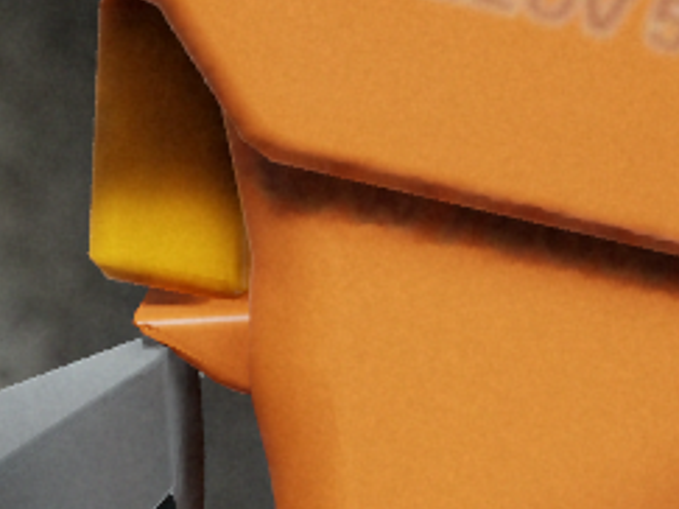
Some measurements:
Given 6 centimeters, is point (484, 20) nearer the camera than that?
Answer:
nope
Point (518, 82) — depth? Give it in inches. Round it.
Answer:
3 inches
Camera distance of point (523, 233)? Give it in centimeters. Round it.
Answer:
9 centimeters
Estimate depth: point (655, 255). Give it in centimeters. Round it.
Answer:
9 centimeters
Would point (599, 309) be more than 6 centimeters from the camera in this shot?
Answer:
yep
